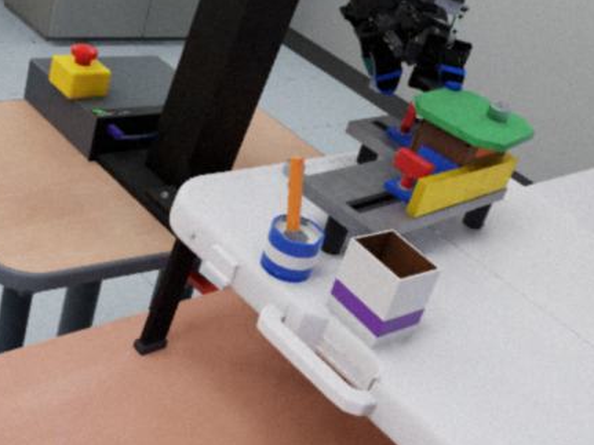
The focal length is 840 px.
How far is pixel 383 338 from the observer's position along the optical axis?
0.750 m

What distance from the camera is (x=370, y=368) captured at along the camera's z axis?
2.449 ft

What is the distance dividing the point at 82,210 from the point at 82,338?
24.1 cm

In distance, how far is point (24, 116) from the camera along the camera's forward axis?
4.457 ft

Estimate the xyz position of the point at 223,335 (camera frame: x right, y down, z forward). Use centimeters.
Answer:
(-9.0, 14.0, 107.0)

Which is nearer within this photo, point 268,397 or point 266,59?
point 268,397

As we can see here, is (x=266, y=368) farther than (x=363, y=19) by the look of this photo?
Yes

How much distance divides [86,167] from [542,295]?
70.6cm

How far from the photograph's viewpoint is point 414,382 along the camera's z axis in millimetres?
727

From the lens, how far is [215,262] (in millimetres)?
841

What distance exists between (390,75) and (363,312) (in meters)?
0.290

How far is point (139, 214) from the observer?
121.1cm

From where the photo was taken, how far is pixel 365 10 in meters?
0.870

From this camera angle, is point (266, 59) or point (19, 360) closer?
point (19, 360)

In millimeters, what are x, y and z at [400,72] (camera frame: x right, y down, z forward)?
(114, -165, 907)

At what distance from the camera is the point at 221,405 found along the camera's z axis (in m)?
0.965

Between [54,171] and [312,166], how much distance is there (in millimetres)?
425

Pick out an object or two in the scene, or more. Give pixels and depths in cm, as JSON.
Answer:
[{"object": "striped cylindrical container", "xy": [280, 266], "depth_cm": 79.5}, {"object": "jig", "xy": [381, 188], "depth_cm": 89.3}, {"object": "emergency stop box", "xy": [86, 77], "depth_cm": 127.7}, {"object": "board", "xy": [465, 109], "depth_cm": 93.4}]
